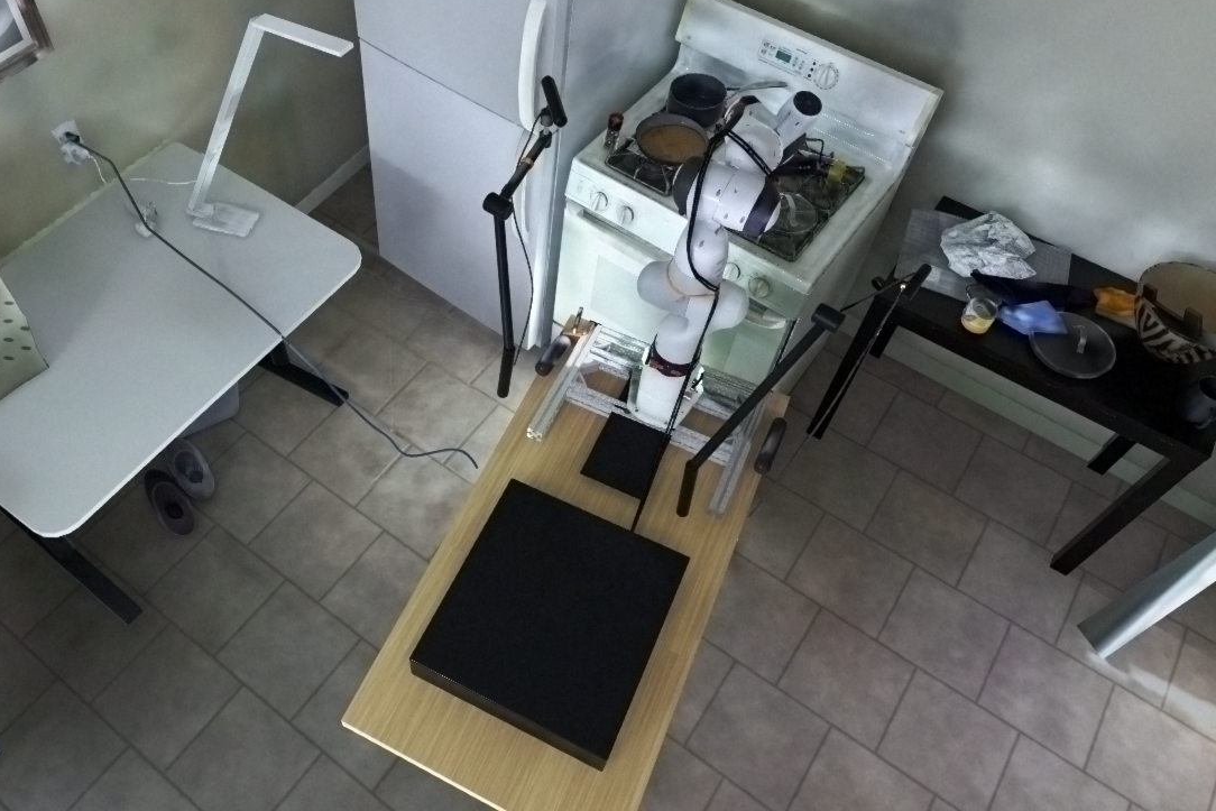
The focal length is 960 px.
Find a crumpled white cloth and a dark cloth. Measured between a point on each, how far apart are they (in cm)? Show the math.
Crumpled white cloth: at (966, 252), depth ≈ 272.0 cm
Dark cloth: at (1058, 298), depth ≈ 267.5 cm
Gap in the image plane ≈ 27.0 cm
Depth gap = 272.0 - 267.5 = 4.5 cm
Distance = √(gap in the image plane² + depth gap²) = √(27.0² + 4.5²) = 27.4 cm
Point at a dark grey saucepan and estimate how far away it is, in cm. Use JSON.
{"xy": [707, 107], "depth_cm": 283.3}
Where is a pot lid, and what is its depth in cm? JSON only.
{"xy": [1094, 351], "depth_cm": 254.6}
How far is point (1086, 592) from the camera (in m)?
2.960
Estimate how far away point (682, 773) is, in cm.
262.2
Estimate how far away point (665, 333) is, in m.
2.270
